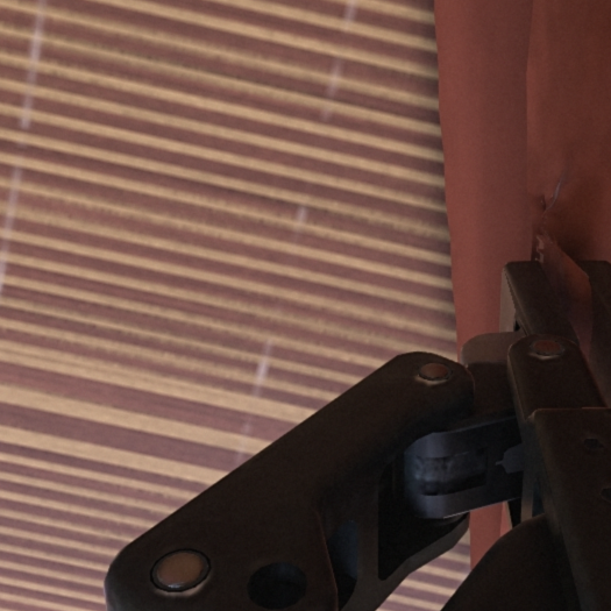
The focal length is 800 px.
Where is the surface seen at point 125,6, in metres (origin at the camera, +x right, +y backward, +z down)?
(-0.050, -0.220, -0.083)

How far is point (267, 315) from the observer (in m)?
0.252

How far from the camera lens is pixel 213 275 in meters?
0.249

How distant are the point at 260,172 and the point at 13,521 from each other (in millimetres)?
149

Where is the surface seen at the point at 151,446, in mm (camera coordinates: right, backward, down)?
(-49, -274, 44)

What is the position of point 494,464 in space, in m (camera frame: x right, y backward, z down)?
(0.028, -0.121, 0.023)

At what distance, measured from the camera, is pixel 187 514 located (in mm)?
93

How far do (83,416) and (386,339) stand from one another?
0.331 feet

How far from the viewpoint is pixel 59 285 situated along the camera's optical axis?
10.05 inches

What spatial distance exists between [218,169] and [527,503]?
0.514ft

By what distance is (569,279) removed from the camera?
0.501ft

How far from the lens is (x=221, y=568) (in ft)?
0.281

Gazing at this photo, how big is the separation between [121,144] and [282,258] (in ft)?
0.189

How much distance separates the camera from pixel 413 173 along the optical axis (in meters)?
0.230

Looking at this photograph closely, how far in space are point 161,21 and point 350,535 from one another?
0.539 feet

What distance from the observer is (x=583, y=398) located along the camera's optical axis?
10.9 centimetres

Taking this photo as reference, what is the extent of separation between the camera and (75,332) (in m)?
0.261
